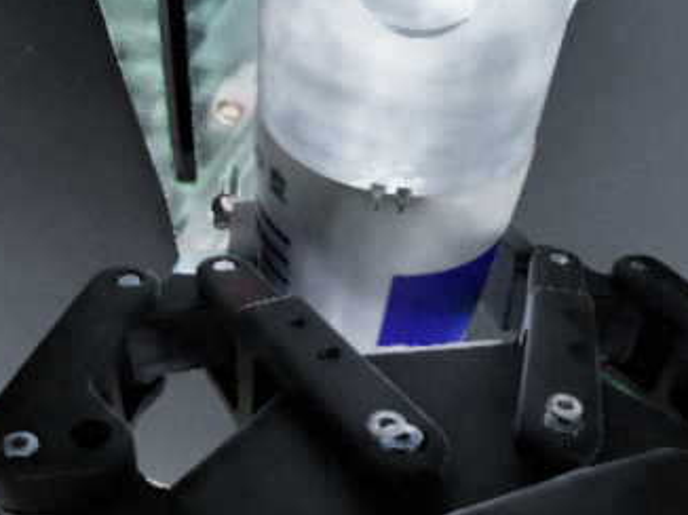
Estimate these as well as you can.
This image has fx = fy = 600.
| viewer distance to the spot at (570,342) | 9.3 cm |
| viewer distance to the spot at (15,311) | 31.5 cm |
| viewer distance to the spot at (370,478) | 7.2 cm |
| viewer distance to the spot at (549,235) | 31.0 cm |
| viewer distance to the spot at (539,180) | 28.0 cm |
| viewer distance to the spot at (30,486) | 6.6 cm |
